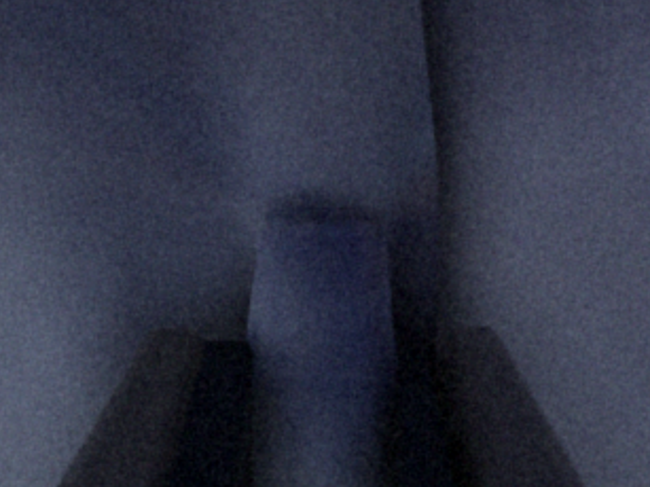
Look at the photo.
1. How far into the scene is the surface at (13,303), counting from the camera? Roughly is fine.
8 cm or so.
2. The surface at (13,303) is how far from the surface at (70,28)? Roughly is fine.
It's about 2 cm.
3. Depth to the surface at (280,407), please. Roughly is fine.
Depth: 7 cm.
4. Give me the range from the camera to the surface at (494,399). Roughly is fine.
The camera is 7 cm from the surface at (494,399).
